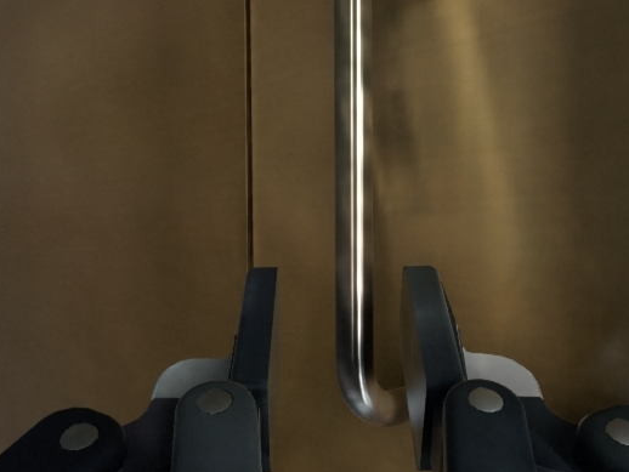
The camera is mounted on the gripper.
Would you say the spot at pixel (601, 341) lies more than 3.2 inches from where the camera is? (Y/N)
Y.
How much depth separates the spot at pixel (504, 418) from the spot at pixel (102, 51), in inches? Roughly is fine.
The gap is 8 inches.
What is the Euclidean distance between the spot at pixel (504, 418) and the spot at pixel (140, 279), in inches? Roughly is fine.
approx 8 inches
